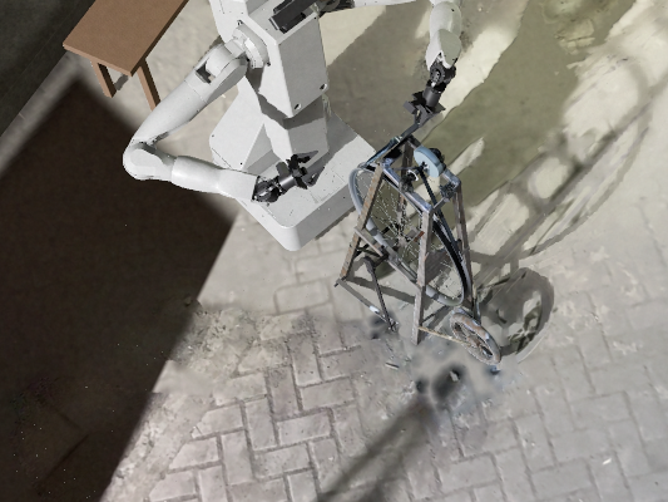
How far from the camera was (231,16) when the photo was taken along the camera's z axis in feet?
14.05

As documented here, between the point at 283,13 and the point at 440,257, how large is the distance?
1.04 m

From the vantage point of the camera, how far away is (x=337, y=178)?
5.00 meters

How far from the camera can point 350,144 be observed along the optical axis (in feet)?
16.64

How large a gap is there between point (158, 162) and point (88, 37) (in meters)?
1.28

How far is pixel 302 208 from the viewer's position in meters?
4.95

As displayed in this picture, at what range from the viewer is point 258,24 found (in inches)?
163.39

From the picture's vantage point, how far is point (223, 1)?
4.13m

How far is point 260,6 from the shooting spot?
4.18m

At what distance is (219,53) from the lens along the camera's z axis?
418.8 centimetres

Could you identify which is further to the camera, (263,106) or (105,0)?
(105,0)

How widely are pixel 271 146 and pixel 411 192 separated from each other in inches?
38.50

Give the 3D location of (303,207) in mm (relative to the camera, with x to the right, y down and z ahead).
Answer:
(-117, -169, 4955)

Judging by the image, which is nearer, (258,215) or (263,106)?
(263,106)

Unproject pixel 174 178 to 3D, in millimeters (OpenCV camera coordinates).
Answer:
(-522, -236, 4167)

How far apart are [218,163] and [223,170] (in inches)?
36.98

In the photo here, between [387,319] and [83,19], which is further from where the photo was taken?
[83,19]
